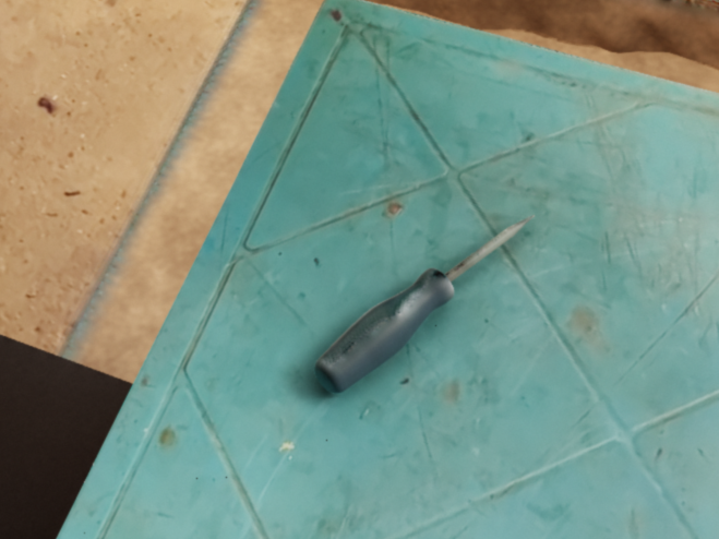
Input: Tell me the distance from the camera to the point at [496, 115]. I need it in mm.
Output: ~899 mm.
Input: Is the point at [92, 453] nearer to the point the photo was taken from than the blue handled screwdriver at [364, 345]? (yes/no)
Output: No.
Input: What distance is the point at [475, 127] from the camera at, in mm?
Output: ~894 mm.
